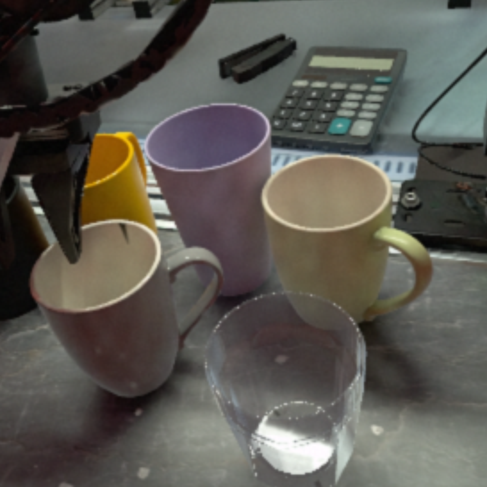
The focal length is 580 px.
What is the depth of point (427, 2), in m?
0.844
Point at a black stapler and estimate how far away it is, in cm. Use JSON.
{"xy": [275, 52], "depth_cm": 74.7}
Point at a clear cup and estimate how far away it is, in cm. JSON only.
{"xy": [284, 391], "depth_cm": 36.0}
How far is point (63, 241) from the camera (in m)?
0.340
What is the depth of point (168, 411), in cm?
38.4
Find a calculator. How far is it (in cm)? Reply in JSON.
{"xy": [314, 102], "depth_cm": 62.1}
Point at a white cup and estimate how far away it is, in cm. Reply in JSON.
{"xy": [136, 300], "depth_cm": 33.1}
